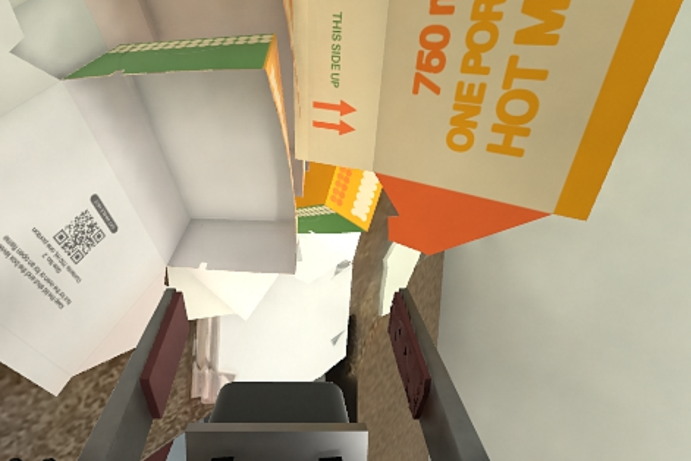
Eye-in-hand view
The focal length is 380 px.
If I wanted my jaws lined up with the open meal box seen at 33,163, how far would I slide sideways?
Left by 13.8 cm
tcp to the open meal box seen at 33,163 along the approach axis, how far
7.9 cm
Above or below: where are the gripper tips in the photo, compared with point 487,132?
Below
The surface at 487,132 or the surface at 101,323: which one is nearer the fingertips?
The surface at 487,132
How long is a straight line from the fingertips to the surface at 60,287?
17.0 cm
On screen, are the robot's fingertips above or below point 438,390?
Above
